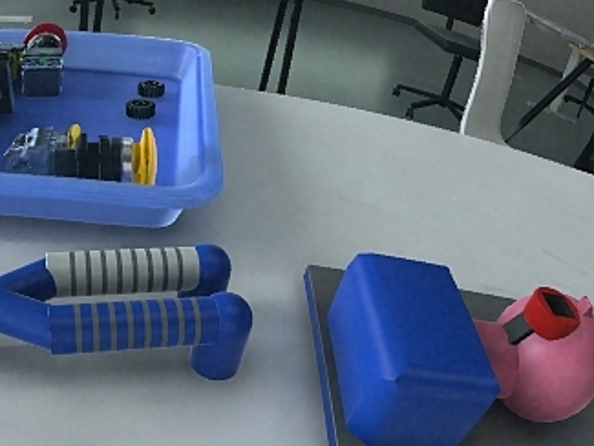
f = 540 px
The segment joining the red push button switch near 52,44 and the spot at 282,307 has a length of 12.1 inches.
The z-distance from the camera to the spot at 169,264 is 8.0 inches.
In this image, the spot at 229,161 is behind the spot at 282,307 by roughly 4.2 inches.
